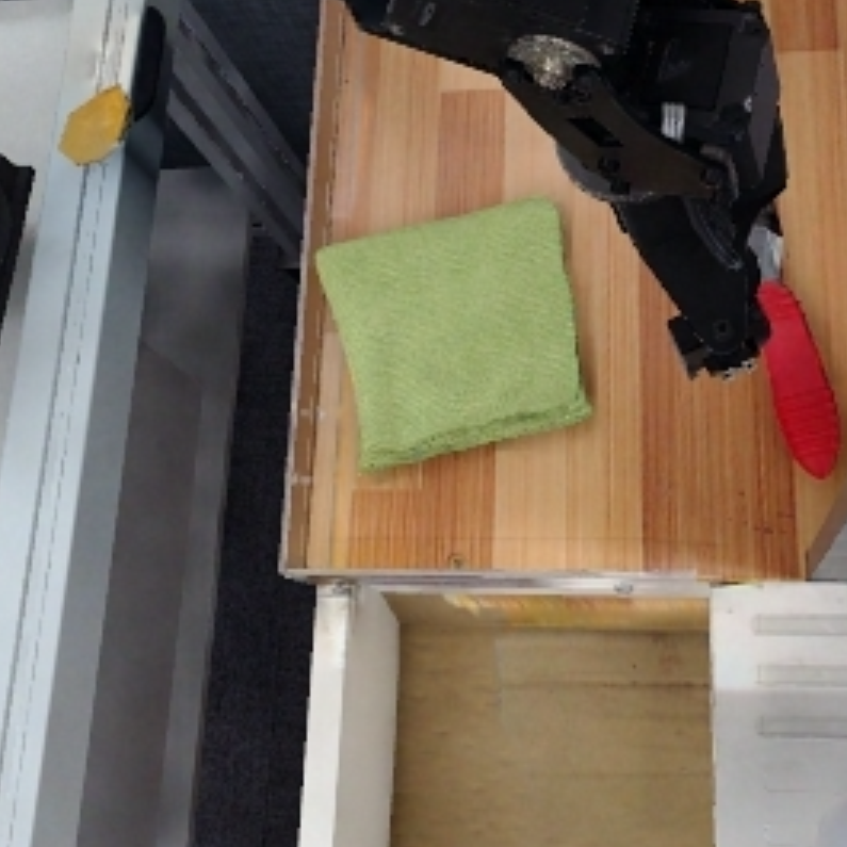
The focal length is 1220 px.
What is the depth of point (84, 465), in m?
0.538
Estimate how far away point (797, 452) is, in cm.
47.0
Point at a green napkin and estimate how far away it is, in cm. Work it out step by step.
Position in the image: (503, 314)
Opposite edges: (345, 356), (575, 307)
Apparent size = √((575 - 345)² + (356 - 307)²) = 235 px
True size ≈ 9.9 cm
Distance = focal length · true size / apparent size = 1220 · 9.9 / 235 = 51.4 cm
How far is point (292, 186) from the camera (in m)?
0.928
